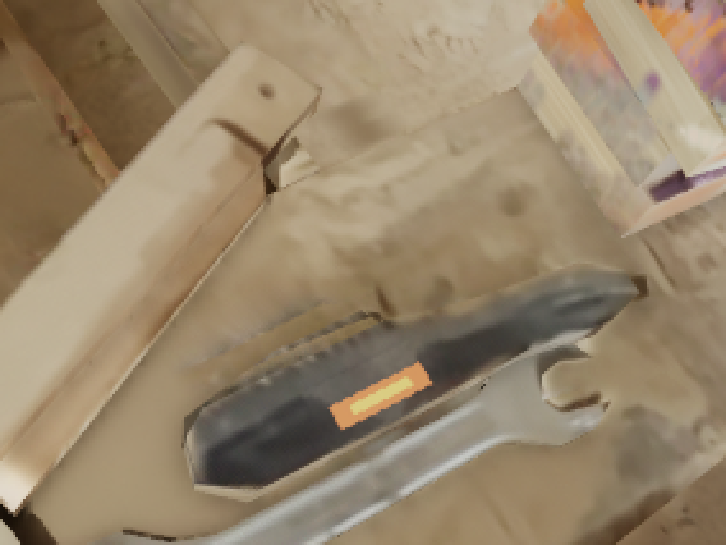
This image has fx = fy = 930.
How much distance separates the camera from the spot at pixel (653, 106)? (in mm)
=> 468
Need depth of the wooden offcut at (149, 200) from the camera. (in mm)
=> 447
Quick one: depth of the spot at pixel (527, 95)? (in mm)
=> 555
How far is the spot at pixel (331, 354) from me, looking through this camera? (in mm)
=> 431
what is distance between the spot at pixel (602, 318) and the wooden offcut at (149, 200)
(in mm)
=> 232
Tell me which of the spot at pixel (26, 392) and the spot at pixel (602, 318) sits nearer to the lens.
=> spot at pixel (26, 392)
